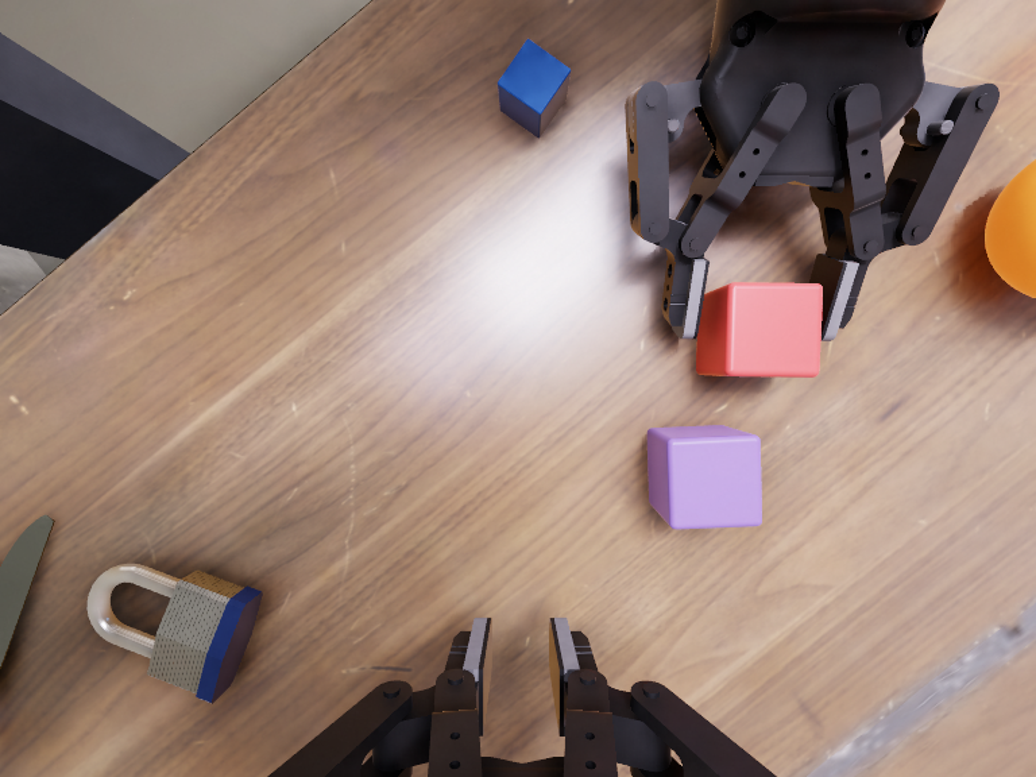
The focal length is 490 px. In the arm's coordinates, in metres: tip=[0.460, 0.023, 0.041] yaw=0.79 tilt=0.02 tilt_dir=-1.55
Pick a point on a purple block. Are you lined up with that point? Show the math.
Purple block: pixel (692, 476)
Spot straight below the gripper: (522, 569)
Error right in the image: about 0.075 m
Error up in the image: about 0.060 m
Image right, in the arm's axes = (cos(yaw), sin(yaw)) = (cos(0.79), sin(0.79)) = (0.704, 0.710)
Image up, in the arm's axes = (-sin(yaw), cos(yaw)) = (-0.710, 0.704)
Move = error right * image right + error up * image up = 0.075 * (0.704, 0.710) + 0.060 * (-0.710, 0.704) = (0.010, 0.095) m
Goal = tip + move = (0.460, 0.023) + (0.010, 0.095) = (0.470, 0.118) m
Length of the move = sqrt(0.010^2 + 0.095^2) = 0.096 m
Lined up (within 0.02 m)? 0.096 >= 0.02, so no
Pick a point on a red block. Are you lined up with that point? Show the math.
Red block: pixel (764, 312)
Spot straight below the gripper: (522, 569)
Error right in the image: about 0.105 m
Error up in the image: about 0.132 m
Image right, in the arm's axes = (cos(yaw), sin(yaw)) = (cos(0.79), sin(0.79)) = (0.704, 0.710)
Image up, in the arm's axes = (-sin(yaw), cos(yaw)) = (-0.710, 0.704)
Move = error right * image right + error up * image up = 0.105 * (0.704, 0.710) + 0.132 * (-0.710, 0.704) = (-0.020, 0.167) m
Goal = tip + move = (0.460, 0.023) + (-0.020, 0.167) = (0.440, 0.190) m
Length of the move = sqrt((-0.020)^2 + 0.167^2) = 0.168 m
Lined up (within 0.02 m)? 0.168 >= 0.02, so no
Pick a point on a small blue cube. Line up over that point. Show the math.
Small blue cube: pixel (536, 77)
Spot straight below the gripper: (522, 569)
Error right in the image: about 0.005 m
Error up in the image: about 0.242 m
Image right, in the arm's axes = (cos(yaw), sin(yaw)) = (cos(0.79), sin(0.79)) = (0.704, 0.710)
Image up, in the arm's axes = (-sin(yaw), cos(yaw)) = (-0.710, 0.704)
Move = error right * image right + error up * image up = 0.005 * (0.704, 0.710) + 0.242 * (-0.710, 0.704) = (-0.168, 0.174) m
Goal = tip + move = (0.460, 0.023) + (-0.168, 0.174) = (0.292, 0.197) m
Length of the move = sqrt((-0.168)^2 + 0.174^2) = 0.242 m
Already lined up (within 0.02 m)? 0.242 >= 0.02, so no
